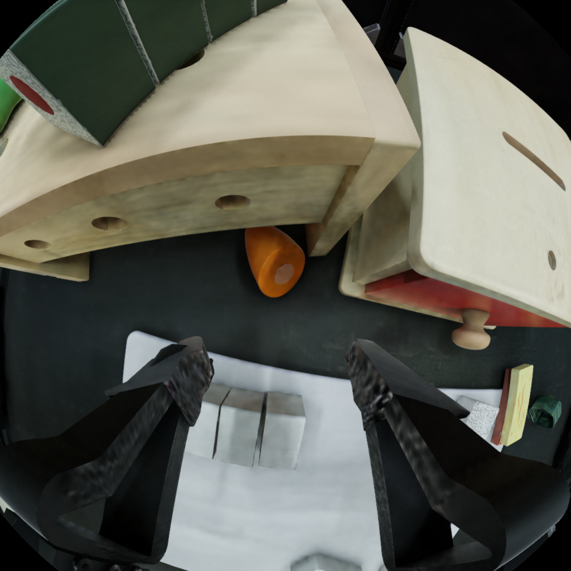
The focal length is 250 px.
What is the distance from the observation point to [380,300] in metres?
0.160

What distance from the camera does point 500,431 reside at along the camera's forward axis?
5.63 inches

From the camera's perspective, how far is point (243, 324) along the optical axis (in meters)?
0.165

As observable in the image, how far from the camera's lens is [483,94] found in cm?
7.0

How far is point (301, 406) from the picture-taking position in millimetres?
133

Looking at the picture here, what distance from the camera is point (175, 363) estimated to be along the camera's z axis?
0.066 m

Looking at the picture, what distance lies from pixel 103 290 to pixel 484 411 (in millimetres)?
316

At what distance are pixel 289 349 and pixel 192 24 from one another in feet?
0.561

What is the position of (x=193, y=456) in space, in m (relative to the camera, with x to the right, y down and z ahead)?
(-0.068, 0.127, 0.148)

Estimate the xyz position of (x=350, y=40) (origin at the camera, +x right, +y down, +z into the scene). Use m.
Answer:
(0.020, -0.075, 0.049)

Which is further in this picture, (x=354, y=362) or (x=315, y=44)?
(x=354, y=362)

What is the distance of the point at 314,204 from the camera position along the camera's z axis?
0.093 m

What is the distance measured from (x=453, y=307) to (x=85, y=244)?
20.4 centimetres

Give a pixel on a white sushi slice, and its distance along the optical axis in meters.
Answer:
(238,403), 0.125 meters

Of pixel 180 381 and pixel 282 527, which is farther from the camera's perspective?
pixel 282 527

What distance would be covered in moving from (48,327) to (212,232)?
188mm

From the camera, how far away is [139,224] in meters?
0.090

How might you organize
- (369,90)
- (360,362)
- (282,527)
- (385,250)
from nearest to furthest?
(369,90), (360,362), (385,250), (282,527)

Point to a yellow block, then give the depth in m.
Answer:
(522, 375), 0.137 m
